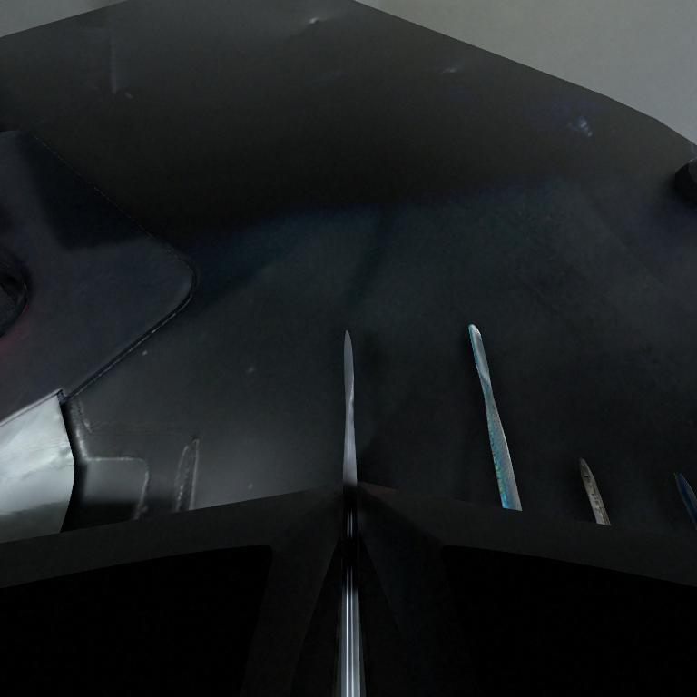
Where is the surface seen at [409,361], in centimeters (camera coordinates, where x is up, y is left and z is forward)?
(-0.6, -2.8, 9.7)

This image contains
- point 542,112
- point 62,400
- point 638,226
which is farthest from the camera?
point 542,112

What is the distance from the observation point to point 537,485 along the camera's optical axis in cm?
8.1

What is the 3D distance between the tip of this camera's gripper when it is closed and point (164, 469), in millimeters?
73

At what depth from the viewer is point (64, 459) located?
80 millimetres

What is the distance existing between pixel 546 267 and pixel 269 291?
15.1 centimetres

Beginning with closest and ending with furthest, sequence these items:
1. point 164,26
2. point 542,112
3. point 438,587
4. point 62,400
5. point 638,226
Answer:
point 438,587
point 62,400
point 638,226
point 542,112
point 164,26

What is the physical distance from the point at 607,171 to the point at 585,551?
0.248 metres

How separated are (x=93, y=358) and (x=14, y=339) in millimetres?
40

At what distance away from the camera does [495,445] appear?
0.073m

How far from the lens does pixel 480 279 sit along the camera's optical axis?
0.113 metres

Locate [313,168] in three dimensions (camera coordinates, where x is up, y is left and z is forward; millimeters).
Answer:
(121, 24, 142)

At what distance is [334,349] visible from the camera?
0.099 meters

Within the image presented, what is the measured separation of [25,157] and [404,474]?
29.8 centimetres

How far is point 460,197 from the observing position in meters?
0.134

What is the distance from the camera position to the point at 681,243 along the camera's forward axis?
0.402ft

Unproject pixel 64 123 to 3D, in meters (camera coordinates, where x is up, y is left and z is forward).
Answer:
(0.167, 0.210, 0.156)

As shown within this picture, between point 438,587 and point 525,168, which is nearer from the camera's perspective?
point 438,587

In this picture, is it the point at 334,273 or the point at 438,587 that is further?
the point at 334,273

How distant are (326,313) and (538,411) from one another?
0.340 ft

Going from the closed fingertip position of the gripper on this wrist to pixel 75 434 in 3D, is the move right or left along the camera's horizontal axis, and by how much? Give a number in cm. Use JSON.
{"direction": "left", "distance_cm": 11.1}

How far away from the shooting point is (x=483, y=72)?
187 millimetres

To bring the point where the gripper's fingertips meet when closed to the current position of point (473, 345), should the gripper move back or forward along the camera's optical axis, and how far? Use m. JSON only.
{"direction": "forward", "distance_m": 0.023}

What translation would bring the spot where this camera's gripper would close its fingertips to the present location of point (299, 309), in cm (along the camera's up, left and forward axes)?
(7.2, 2.5, 3.5)

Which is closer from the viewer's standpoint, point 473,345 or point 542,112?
point 473,345

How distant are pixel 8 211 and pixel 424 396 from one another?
253mm

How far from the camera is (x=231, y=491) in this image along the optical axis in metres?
0.080
